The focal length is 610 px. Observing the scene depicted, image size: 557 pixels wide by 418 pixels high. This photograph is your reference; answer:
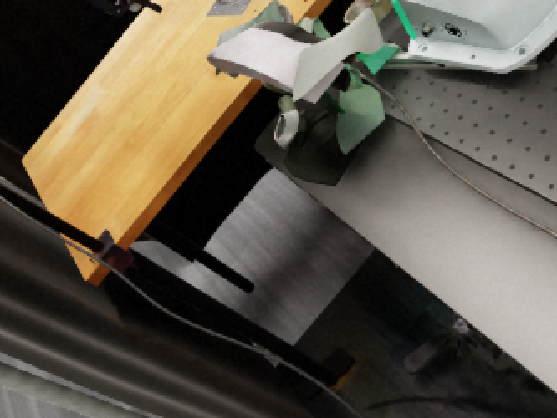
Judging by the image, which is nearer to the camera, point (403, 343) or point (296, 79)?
point (296, 79)

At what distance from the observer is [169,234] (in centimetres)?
176.2

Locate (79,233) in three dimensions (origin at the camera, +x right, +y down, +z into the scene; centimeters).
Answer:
(-34.4, 4.2, 104.1)

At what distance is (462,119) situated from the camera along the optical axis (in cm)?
76.5

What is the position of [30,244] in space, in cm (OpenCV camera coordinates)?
(-49.0, 7.1, 118.5)

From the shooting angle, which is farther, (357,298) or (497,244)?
(357,298)

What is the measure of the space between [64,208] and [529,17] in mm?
935

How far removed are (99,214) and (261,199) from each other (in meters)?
1.11

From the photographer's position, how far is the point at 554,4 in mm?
711

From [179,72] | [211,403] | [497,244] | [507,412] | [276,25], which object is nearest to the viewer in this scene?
[497,244]

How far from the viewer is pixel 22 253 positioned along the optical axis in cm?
112.1

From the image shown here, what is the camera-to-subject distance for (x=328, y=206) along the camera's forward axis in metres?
0.84

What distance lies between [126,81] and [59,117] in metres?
0.25

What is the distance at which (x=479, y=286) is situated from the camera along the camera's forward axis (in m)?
0.66

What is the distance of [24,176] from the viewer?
222.1cm

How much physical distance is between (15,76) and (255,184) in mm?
942

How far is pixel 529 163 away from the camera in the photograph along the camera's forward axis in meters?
0.68

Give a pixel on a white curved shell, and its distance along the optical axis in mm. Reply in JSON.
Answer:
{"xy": [318, 69], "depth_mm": 704}
